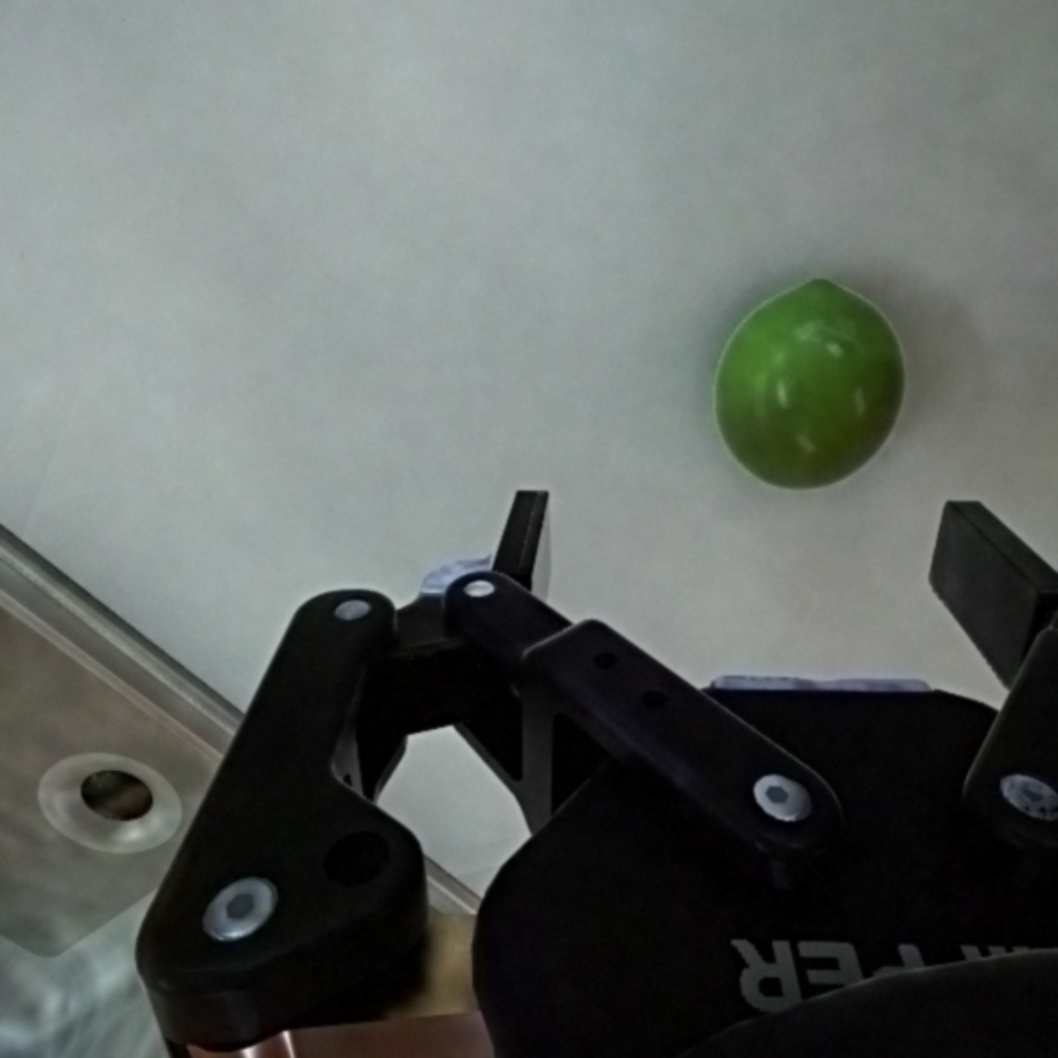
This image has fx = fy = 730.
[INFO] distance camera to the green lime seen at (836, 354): 20.1 cm
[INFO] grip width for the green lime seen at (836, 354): 6.0 cm
